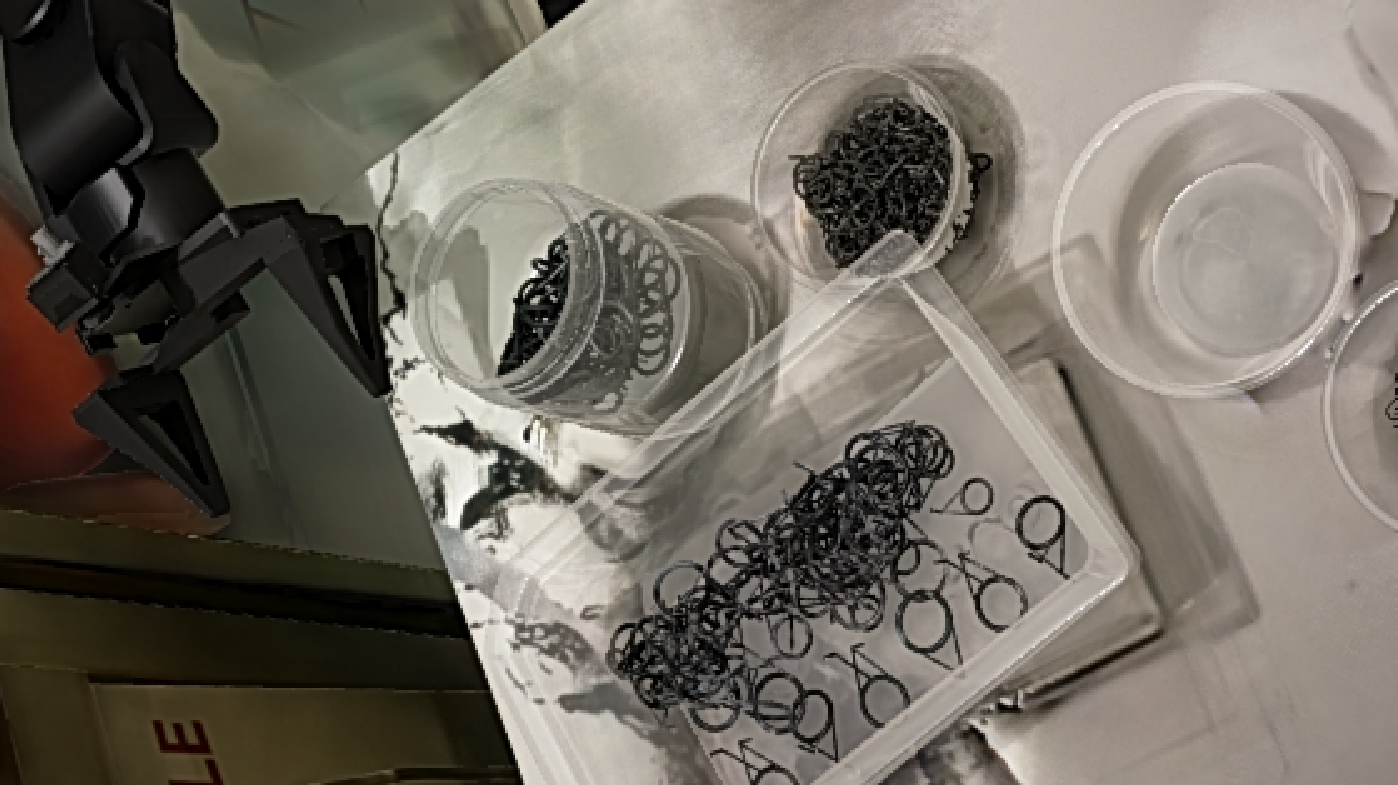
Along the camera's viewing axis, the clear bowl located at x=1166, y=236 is 99.2 cm out.
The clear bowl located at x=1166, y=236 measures 11.9 cm across.
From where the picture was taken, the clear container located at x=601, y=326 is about 99.0 cm away.
